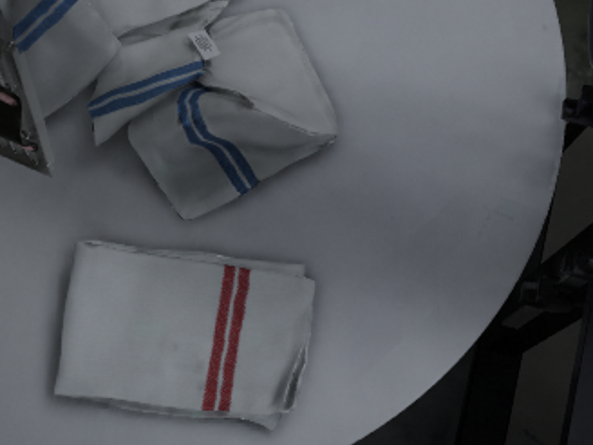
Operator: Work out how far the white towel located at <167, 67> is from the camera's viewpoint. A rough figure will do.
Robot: about 108 centimeters
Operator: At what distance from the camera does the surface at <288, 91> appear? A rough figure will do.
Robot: about 112 centimeters
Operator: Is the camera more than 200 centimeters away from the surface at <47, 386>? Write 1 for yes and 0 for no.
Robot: 0
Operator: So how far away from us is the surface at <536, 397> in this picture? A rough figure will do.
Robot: about 184 centimeters
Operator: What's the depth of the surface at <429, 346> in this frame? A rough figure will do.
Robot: about 108 centimeters
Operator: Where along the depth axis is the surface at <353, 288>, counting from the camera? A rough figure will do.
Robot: about 109 centimeters
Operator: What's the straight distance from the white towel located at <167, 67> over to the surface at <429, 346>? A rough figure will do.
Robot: about 37 centimeters
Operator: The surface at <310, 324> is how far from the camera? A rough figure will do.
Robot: about 106 centimeters
